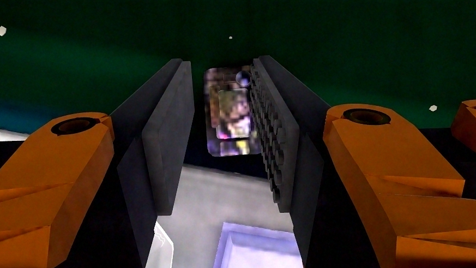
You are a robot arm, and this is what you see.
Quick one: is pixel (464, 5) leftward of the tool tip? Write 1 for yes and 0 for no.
0
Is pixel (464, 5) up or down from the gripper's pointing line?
To aim directly at pixel (464, 5), the end effector must shift, in its own frame, up.
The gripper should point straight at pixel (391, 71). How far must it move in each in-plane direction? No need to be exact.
About 8 cm to the right and 0 cm up.
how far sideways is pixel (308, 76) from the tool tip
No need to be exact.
Looks like 4 cm to the right.
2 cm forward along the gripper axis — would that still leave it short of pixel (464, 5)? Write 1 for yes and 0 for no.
1
